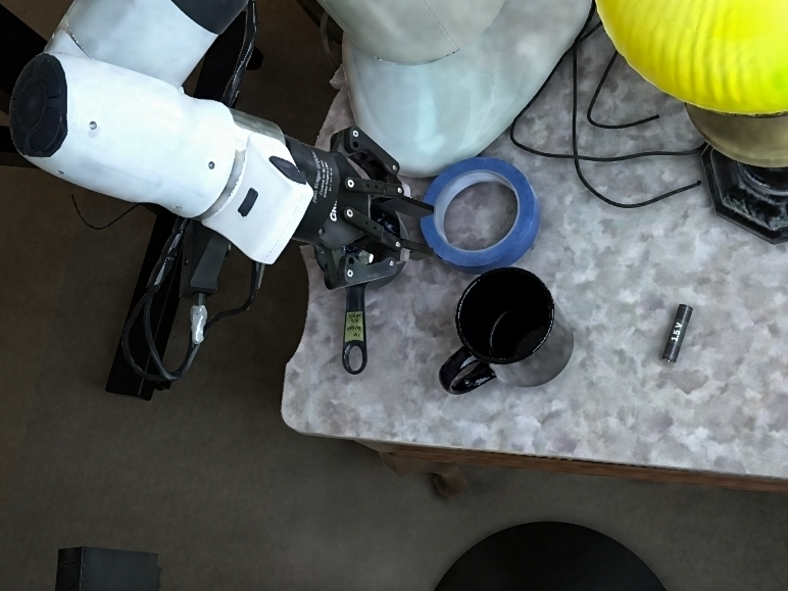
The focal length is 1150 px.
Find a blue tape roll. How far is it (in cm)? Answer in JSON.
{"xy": [456, 174], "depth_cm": 105.3}
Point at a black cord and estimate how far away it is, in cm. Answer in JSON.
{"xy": [577, 43], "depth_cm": 108.6}
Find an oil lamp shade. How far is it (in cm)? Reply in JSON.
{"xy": [758, 42], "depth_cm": 62.4}
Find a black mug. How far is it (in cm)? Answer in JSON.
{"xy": [539, 348], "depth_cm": 90.3}
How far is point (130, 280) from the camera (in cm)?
180.3
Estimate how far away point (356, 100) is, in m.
1.106
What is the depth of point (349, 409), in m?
1.030
